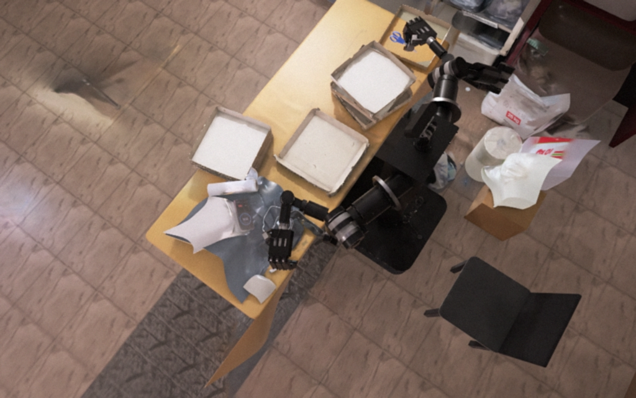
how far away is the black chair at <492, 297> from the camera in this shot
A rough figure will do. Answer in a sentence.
The camera is 2.4 meters from the black chair at <492, 297>.
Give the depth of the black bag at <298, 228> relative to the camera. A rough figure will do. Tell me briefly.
2.2 meters or so.
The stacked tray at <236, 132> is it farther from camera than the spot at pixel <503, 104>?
no
